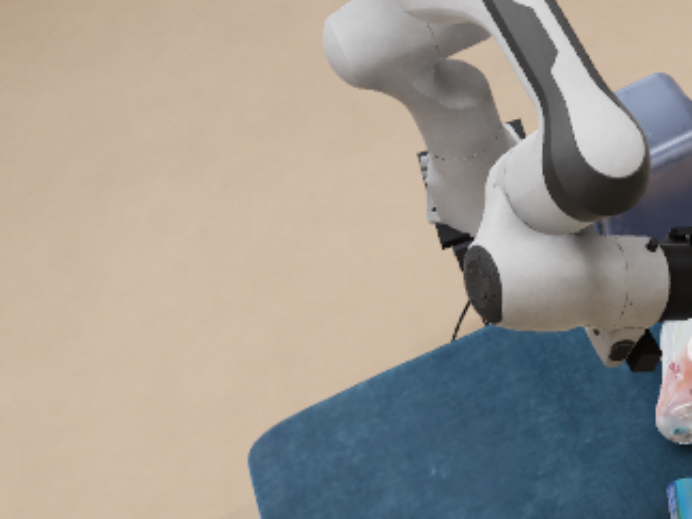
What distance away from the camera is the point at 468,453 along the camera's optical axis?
4.688ft

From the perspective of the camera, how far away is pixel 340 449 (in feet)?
4.936

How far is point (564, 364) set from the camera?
146.7 centimetres

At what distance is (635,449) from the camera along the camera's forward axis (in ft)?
4.419

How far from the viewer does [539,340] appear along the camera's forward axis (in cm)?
150.6

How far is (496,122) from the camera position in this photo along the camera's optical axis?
1.565m

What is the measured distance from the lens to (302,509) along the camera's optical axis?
1464mm

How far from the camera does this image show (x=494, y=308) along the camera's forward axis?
0.988 metres

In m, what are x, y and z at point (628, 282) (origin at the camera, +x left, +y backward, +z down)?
(-0.256, -1.005, 0.021)

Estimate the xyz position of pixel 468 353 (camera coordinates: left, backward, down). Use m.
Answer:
(-0.169, -1.534, 0.128)

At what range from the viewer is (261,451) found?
1.548 m

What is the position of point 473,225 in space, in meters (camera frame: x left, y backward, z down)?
(-0.187, -1.650, -0.048)
